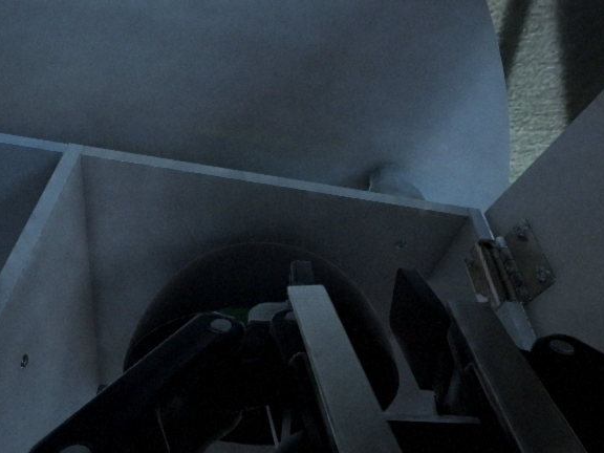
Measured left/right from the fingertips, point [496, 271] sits 9.8 cm to the right.
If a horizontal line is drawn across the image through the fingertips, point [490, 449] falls below it.
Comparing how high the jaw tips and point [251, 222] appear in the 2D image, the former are lower.
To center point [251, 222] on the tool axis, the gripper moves 3.8 cm to the left and 2.7 cm down.
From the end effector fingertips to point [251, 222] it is 15.7 cm.
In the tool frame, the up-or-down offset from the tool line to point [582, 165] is 2.2 cm up.
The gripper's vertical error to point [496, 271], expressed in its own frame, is 3.8 cm down.
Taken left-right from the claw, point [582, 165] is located 13.1 cm to the right.
